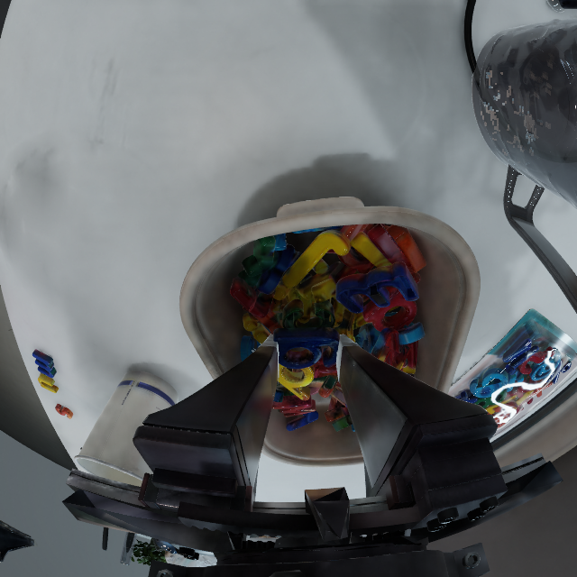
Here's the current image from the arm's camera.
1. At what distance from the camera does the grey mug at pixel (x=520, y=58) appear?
0.056 metres
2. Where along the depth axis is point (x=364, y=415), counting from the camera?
0.100 metres
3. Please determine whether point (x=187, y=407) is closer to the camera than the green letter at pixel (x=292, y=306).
yes
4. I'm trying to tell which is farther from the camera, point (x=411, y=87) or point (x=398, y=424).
point (x=411, y=87)
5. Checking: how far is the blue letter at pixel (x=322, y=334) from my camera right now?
0.132 metres
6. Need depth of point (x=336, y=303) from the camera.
0.140 metres
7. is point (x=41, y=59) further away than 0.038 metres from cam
yes
